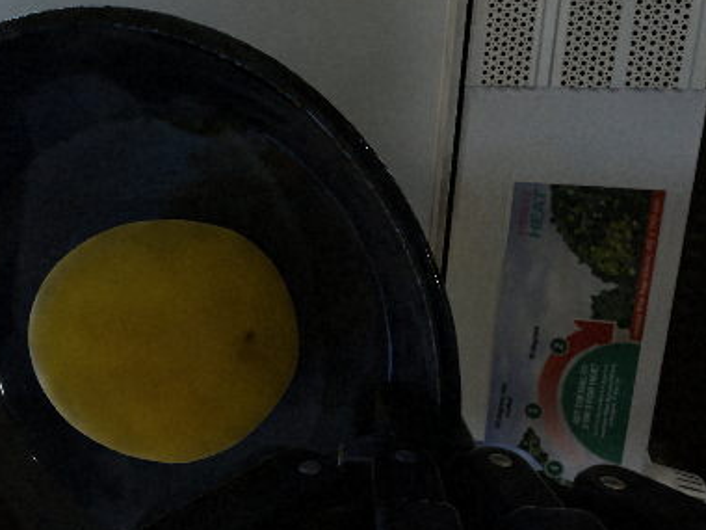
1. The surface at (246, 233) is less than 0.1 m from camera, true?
No.
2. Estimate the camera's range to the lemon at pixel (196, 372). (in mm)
149 mm or so.
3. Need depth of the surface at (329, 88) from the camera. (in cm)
Approximately 23.1 cm.
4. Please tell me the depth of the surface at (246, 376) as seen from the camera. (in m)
0.156 m, roughly.
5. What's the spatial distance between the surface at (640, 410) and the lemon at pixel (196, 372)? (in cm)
It's about 31.4 cm.
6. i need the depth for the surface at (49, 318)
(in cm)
I'd estimate 15.7 cm.
